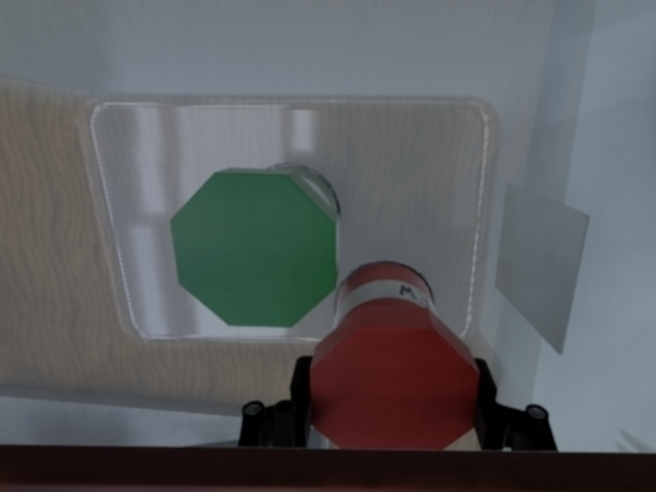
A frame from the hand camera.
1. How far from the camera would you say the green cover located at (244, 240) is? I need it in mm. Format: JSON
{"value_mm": 143}
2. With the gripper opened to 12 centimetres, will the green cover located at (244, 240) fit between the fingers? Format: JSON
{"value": true}
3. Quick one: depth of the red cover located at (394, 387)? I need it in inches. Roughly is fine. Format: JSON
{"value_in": 5}
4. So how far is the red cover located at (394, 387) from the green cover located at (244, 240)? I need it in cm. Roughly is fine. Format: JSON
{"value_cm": 8}
